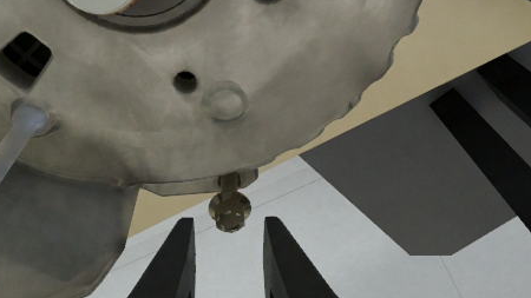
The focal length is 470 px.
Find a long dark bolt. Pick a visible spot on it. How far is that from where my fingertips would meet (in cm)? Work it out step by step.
Where the fingertips would meet: pixel (229, 237), depth ≈ 10.8 cm
Long dark bolt: pixel (238, 206), depth ≈ 11.2 cm
Forward = object depth − fingertip depth = 11.2 − 10.8 = 0.4 cm
Right of the fingertips ≈ 0.2 cm
Down from the fingertips ≈ -0.6 cm
Straight-line distance = √(forward² + right² + down²) = √(0.4² + 0.2² + (-0.6)²) = 0.7 cm
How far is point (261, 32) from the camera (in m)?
0.091
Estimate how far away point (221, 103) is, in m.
0.097
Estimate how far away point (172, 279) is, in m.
0.077
